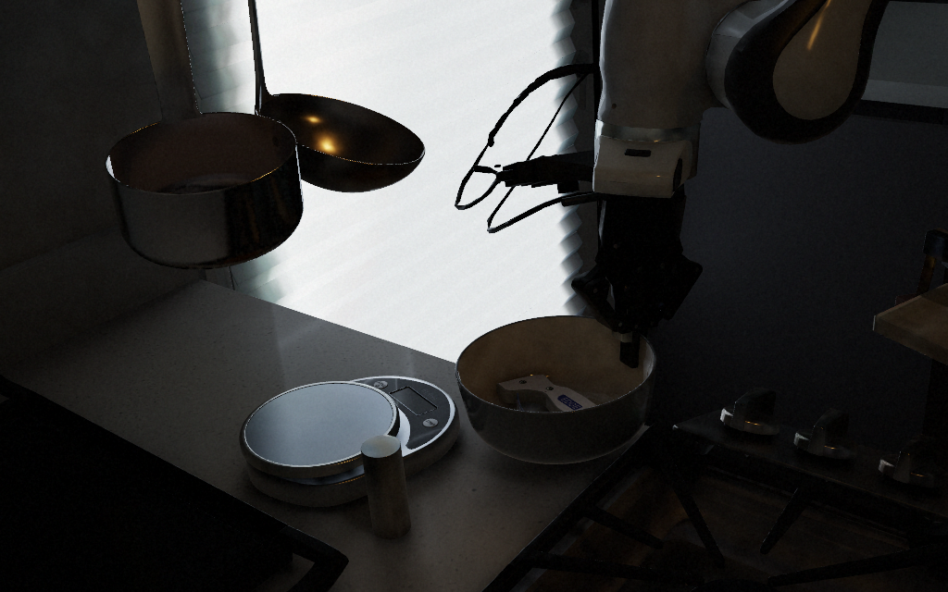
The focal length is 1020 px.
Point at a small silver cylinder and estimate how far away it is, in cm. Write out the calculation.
Position in the image: (391, 514)
Edges: (380, 434), (396, 539)
Span in pixels = √((396 − 380)² + (539 − 434)²) = 106 px
True span ≈ 8.7 cm
Distance = focal length × true span / span in pixels = 1020 × 8.7 / 106 = 83.7 cm
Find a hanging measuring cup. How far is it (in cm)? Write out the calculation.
Position in the image: (215, 178)
Edges: (117, 142), (280, 120)
Span in pixels = √((280 − 117)² + (142 − 120)²) = 164 px
True span ≈ 6.5 cm
Distance = focal length × true span / span in pixels = 1020 × 6.5 / 164 = 40.4 cm
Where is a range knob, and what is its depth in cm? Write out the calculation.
Position in the image: (745, 413)
Edges: (750, 387), (750, 435)
Span in pixels = 435 − 387 = 48 px
True span ≈ 4.3 cm
Distance = focal length × true span / span in pixels = 1020 × 4.3 / 48 = 91.4 cm
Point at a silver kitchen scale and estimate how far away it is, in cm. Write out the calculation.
Position in the image: (330, 436)
Edges: (246, 459), (459, 417)
Span in pixels = √((459 − 246)² + (459 − 417)²) = 217 px
True span ≈ 19.6 cm
Distance = focal length × true span / span in pixels = 1020 × 19.6 / 217 = 92.1 cm
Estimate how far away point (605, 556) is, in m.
0.80
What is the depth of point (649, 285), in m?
0.91
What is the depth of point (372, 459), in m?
0.79
